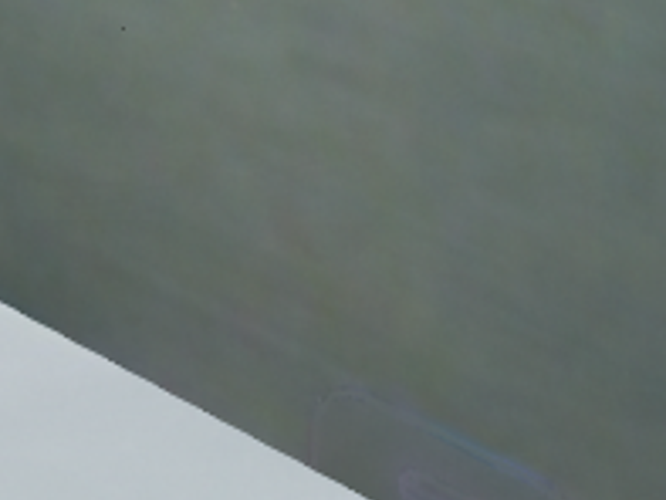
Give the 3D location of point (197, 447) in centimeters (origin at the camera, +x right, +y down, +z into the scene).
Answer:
(-8.7, 12.7, 390.7)

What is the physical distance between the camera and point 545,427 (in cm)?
399.9

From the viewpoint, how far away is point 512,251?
3984 millimetres

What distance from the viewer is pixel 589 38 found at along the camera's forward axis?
152.86 inches

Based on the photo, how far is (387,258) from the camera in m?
4.080

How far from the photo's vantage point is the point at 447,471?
13.395 feet

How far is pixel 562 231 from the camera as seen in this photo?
3943mm

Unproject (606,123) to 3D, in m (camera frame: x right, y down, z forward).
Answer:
(0.174, -0.081, 3.889)

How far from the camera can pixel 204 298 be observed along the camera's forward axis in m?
4.235

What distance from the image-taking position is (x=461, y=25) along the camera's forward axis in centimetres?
397.1

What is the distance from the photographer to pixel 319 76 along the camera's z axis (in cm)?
408.9

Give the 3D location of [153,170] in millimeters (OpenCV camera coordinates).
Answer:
(-125, -55, 4245)
